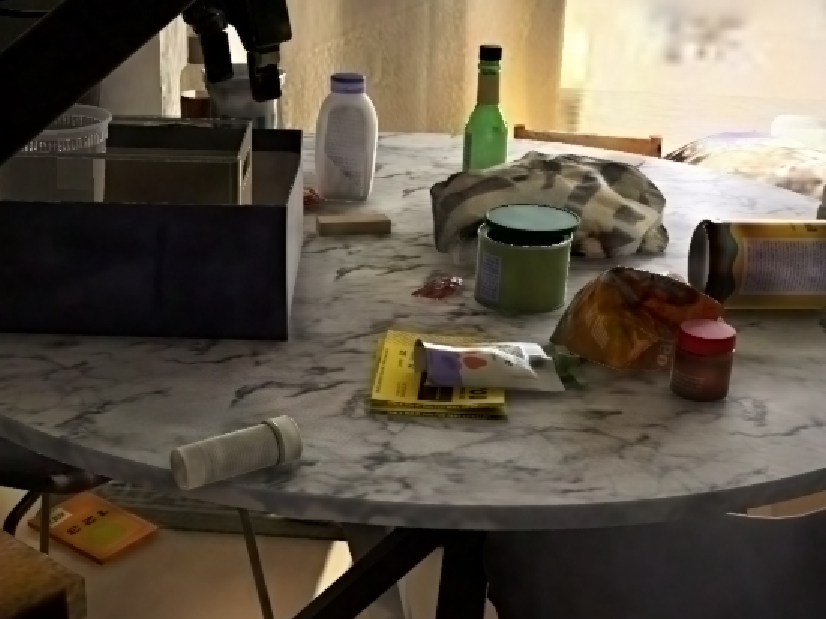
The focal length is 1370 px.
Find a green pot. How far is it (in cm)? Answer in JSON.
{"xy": [541, 270], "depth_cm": 121.6}
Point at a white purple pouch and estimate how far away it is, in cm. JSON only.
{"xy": [450, 358], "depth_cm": 106.7}
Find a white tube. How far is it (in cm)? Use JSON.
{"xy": [246, 447], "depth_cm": 92.2}
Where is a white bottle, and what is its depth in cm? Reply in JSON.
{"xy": [338, 116], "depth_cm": 150.3}
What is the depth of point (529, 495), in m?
0.920
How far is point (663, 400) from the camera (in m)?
1.067
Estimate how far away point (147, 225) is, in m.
1.118
